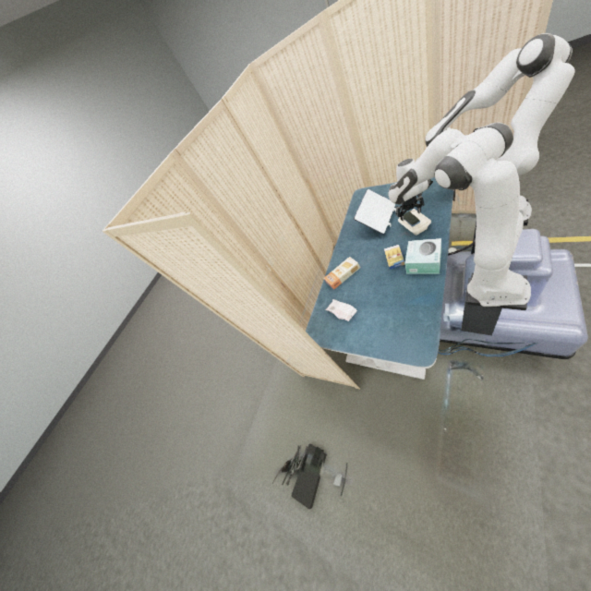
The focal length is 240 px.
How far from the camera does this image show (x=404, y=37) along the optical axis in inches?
56.17

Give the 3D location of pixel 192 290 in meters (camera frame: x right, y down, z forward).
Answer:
(-0.487, -0.024, 1.138)

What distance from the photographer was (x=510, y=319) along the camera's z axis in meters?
1.333

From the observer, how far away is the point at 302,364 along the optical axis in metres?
1.734

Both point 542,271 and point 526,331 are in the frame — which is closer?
point 542,271

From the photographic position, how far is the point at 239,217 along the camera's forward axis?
1483mm

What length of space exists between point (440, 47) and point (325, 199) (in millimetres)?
1209

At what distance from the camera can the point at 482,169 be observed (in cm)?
72.0

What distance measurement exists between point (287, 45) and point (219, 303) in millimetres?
1681

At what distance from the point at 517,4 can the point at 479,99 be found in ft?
2.035

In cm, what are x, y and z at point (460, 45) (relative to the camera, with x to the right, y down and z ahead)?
(94.6, -143.4, 137.9)

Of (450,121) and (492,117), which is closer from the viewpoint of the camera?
(450,121)

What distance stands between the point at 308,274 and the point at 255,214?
0.799m

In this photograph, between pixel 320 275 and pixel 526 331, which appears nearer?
pixel 526 331

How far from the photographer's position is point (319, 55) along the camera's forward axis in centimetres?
155.7

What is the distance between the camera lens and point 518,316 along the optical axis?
52.33 inches

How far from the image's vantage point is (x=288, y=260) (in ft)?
6.318
